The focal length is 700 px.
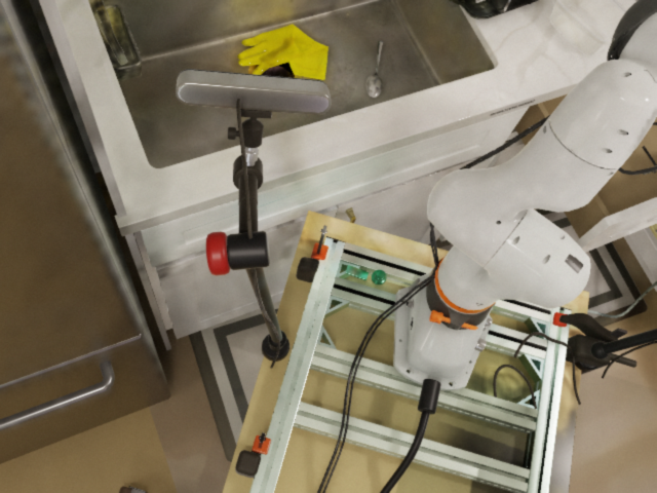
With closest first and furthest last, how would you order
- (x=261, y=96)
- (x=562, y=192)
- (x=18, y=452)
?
(x=261, y=96) → (x=562, y=192) → (x=18, y=452)

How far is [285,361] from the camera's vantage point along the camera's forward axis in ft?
4.295

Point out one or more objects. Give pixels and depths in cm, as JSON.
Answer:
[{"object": "yellow rubber glove", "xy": [287, 50], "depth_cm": 163.0}, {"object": "silver spoon", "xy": [374, 88], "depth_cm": 161.5}]

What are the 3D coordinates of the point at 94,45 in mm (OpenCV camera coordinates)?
(-432, -371, 1299)

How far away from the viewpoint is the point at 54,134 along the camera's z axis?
675 mm

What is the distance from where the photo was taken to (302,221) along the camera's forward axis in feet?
4.916

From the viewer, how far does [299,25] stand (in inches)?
65.48

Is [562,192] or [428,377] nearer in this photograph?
[562,192]

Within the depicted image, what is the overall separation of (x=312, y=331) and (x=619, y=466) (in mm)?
1275

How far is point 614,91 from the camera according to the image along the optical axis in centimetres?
81.1

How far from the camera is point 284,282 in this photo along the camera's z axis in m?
1.868

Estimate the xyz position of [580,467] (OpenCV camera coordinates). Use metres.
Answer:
(0.737, 0.647, 2.055)

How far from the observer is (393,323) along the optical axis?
4.482 feet

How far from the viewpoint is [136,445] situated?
1.926 metres

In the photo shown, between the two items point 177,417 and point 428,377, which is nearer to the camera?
point 428,377

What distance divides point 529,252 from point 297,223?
0.631 metres

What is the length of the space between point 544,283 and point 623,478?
1.374m

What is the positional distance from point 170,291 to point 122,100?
1.528 ft
